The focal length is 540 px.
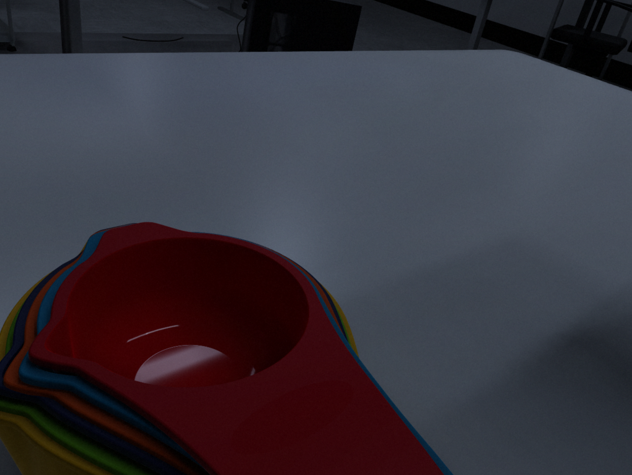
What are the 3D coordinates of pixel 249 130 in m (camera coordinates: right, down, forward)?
(-0.049, -0.078, 0.395)

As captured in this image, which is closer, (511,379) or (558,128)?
(511,379)

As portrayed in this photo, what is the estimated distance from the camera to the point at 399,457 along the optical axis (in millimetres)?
100

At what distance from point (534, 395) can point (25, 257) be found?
0.217m

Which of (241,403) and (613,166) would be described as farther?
(613,166)

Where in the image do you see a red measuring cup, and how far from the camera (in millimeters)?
[163,316], 155 millimeters

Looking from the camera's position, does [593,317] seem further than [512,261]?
No

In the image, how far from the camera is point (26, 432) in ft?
0.339

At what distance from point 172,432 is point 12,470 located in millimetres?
88

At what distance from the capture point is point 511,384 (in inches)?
8.48

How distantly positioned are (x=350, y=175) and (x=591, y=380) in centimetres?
19.0

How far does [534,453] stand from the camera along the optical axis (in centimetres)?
18.8

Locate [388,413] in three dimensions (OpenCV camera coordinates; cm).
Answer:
(1.4, 3.5, 10.7)

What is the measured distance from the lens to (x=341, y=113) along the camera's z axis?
18.24 inches

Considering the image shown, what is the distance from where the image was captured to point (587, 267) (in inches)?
12.08

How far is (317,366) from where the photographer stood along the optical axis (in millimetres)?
115

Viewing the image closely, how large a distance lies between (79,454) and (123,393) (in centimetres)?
1.4

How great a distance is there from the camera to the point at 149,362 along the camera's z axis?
0.474ft
